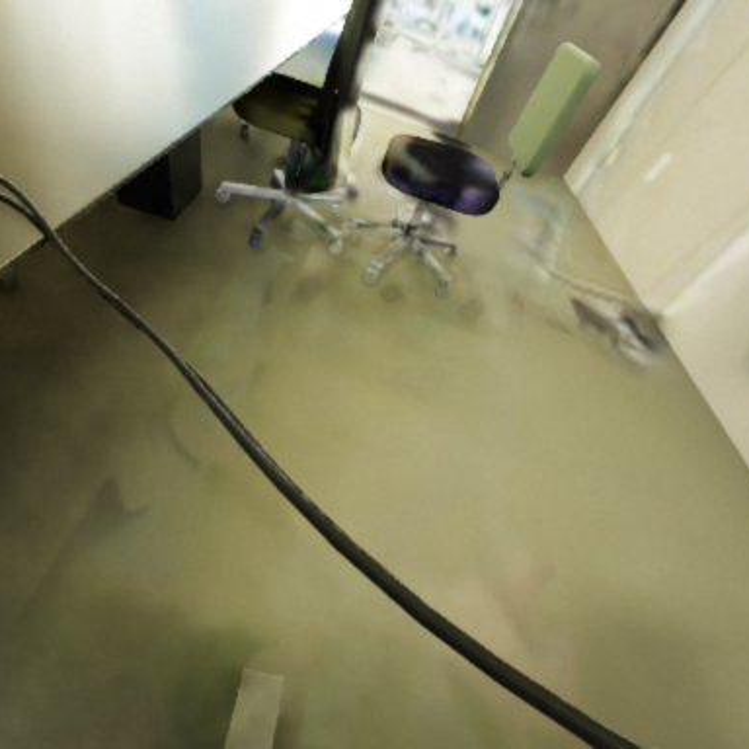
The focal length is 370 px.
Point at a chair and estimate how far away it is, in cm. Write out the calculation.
Position in the image: (301, 114)
Edges: (232, 109), (358, 131)
Apparent size = √((358 - 232)² + (131 - 109)²) = 128 px
Actual size ≈ 44.0 cm
Distance = focal length × actual size / apparent size = 370 × 44.0 / 128 = 127.2 cm
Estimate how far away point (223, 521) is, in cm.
84.2
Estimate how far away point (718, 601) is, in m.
1.040
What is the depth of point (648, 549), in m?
1.089
